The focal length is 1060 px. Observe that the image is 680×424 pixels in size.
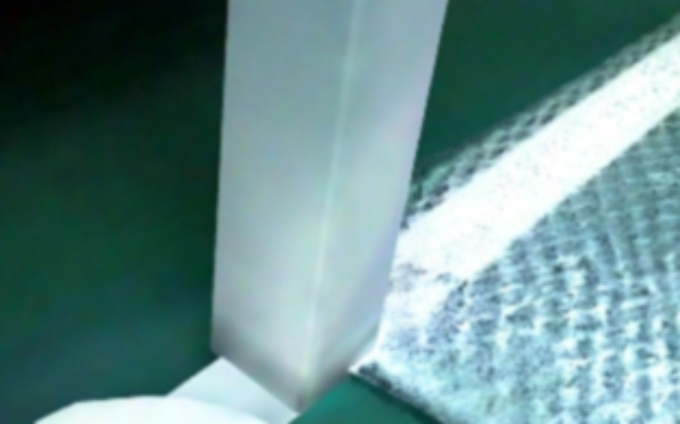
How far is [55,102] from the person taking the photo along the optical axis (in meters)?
0.472

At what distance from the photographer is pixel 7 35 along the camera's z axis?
506 mm

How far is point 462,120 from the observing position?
0.503 m

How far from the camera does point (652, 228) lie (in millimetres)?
415

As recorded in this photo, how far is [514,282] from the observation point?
0.385 metres

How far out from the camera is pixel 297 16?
0.851 feet

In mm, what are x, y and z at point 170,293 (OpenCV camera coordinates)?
(-61, 30, 394)

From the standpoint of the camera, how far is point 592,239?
16.09 inches

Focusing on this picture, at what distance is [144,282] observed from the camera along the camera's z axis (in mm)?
396

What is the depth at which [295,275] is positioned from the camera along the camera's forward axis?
1.010 ft

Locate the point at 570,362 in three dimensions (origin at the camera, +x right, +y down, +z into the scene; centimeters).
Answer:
(7.9, 5.1, 35.3)

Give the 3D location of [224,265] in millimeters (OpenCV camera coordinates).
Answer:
(-35, 17, 331)
